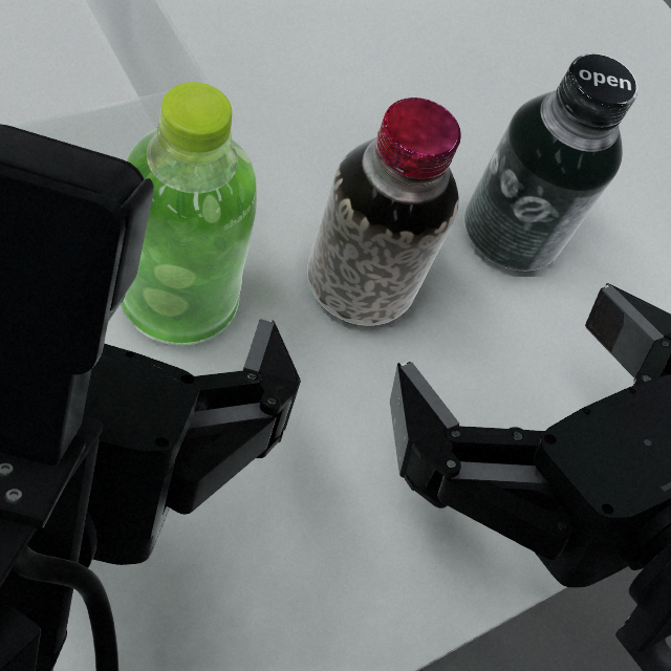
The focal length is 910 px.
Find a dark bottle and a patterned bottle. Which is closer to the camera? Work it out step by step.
Dark bottle: at (528, 221), depth ≈ 51.6 cm
Patterned bottle: at (382, 206), depth ≈ 43.7 cm
Depths: 43.7 < 51.6
Answer: patterned bottle
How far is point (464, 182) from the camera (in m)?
0.592
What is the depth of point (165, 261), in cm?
42.1
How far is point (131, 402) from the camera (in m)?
0.297
